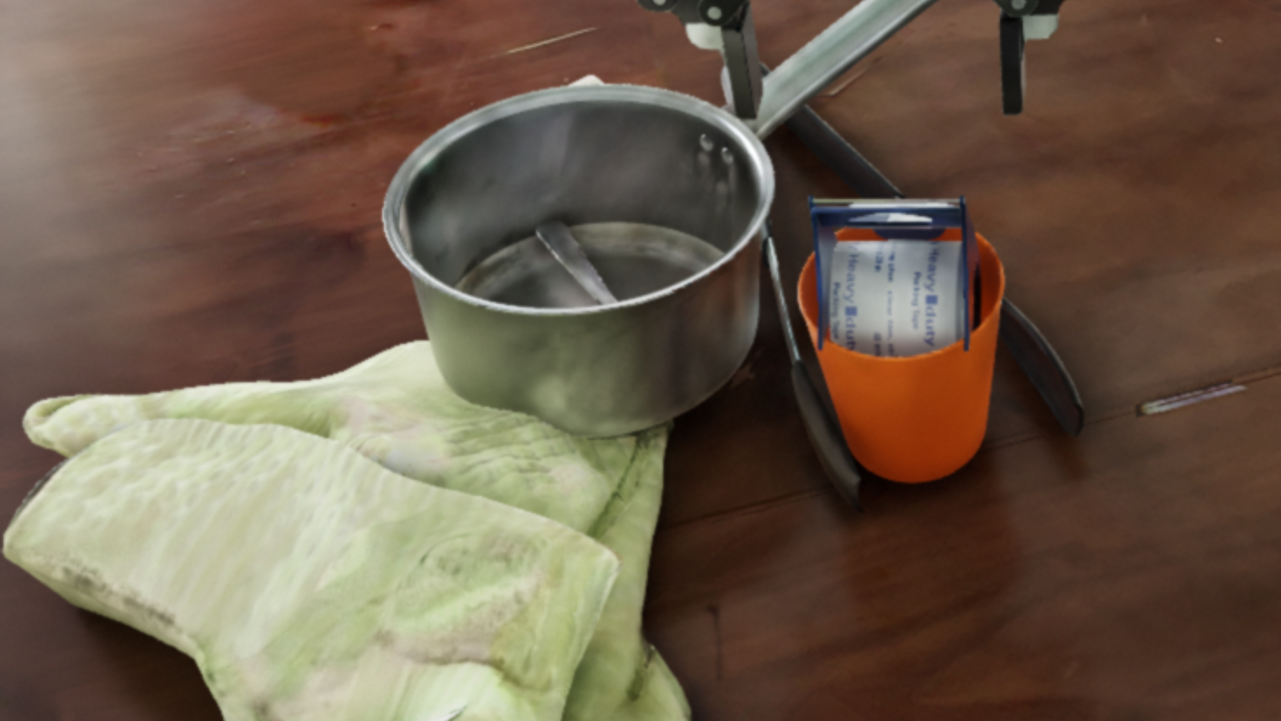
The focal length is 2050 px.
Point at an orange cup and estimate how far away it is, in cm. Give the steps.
Location: (913, 402)
Edge pixels: (824, 372), (994, 351)
Span in pixels = sqrt((994 - 824)^2 + (372 - 351)^2) = 171 px
Actual span ≈ 6.4 cm
Distance from the camera = focal length * actual span / span in pixels = 2050 * 6.4 / 171 = 76.7 cm
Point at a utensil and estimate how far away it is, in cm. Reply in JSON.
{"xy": [833, 458], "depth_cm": 78.5}
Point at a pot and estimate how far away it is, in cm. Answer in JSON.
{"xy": [486, 297], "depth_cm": 87.9}
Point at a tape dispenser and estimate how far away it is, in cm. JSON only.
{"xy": [918, 292], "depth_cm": 74.7}
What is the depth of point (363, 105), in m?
1.008
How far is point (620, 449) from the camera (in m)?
0.802
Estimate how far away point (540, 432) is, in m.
0.788
